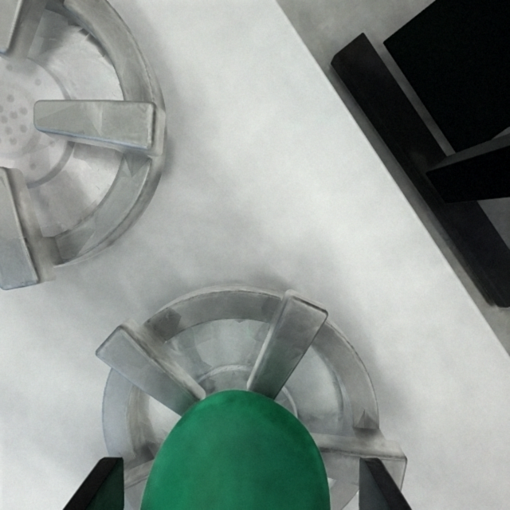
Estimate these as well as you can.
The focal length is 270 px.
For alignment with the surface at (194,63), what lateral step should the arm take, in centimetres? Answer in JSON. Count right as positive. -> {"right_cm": -2.1}
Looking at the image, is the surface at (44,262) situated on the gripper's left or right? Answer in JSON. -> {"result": "left"}
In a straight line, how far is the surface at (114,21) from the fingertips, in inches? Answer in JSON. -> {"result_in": 7.0}
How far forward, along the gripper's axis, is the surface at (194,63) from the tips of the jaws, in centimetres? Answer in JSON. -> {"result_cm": 2.0}
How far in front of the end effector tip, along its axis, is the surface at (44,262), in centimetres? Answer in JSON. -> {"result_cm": 0.9}
